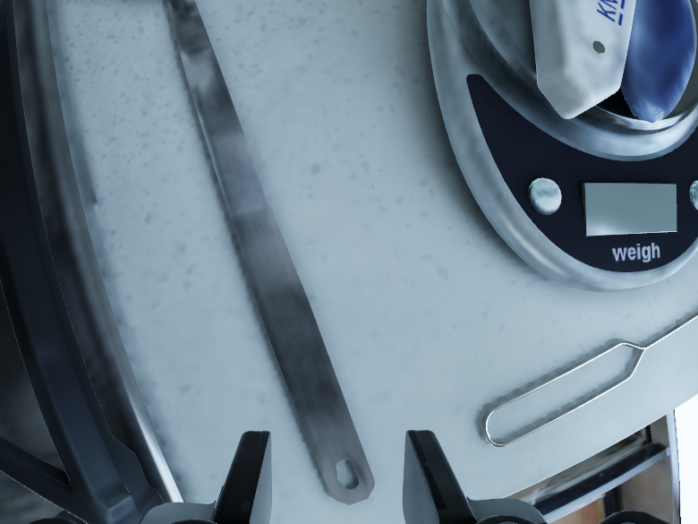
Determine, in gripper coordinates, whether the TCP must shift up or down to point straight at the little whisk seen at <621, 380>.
down
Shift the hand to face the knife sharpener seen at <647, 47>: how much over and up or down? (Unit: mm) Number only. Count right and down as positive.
119, -129
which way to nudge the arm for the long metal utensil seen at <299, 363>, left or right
left
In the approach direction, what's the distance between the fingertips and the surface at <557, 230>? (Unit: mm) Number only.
72
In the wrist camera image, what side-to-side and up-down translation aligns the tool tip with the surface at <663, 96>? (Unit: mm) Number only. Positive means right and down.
123, -109
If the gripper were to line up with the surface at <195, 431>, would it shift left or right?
left
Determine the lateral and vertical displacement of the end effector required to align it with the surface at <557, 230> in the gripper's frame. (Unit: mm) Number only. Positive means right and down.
87, -56
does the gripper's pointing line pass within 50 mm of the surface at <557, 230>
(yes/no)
no
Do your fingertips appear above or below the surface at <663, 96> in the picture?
below
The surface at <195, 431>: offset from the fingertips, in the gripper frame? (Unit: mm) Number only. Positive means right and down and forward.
-58, 29, 81
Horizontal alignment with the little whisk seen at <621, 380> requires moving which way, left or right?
right
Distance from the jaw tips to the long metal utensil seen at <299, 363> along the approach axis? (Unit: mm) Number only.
83
